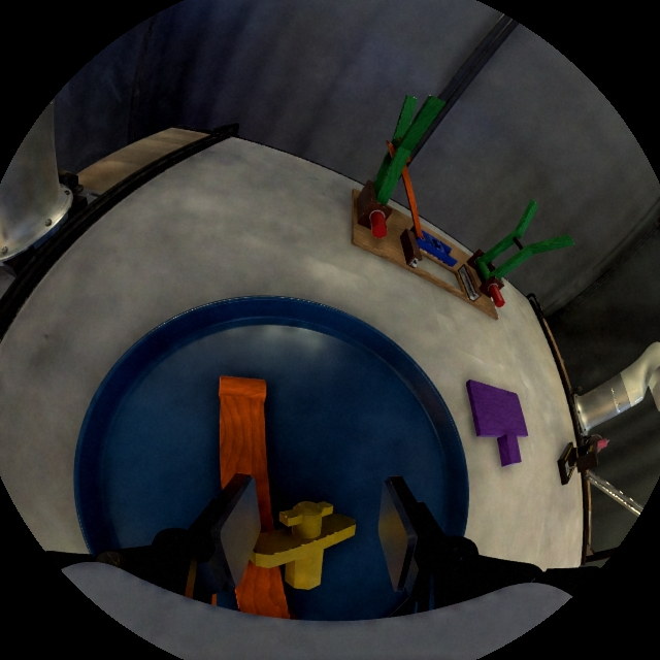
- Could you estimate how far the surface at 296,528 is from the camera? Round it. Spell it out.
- Nine centimetres.
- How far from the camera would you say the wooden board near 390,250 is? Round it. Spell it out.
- Thirty-one centimetres.
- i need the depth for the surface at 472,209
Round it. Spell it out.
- Sixty-two centimetres.
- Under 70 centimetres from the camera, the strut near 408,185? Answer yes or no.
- Yes.
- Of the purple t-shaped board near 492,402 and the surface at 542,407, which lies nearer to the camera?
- The purple t-shaped board near 492,402.
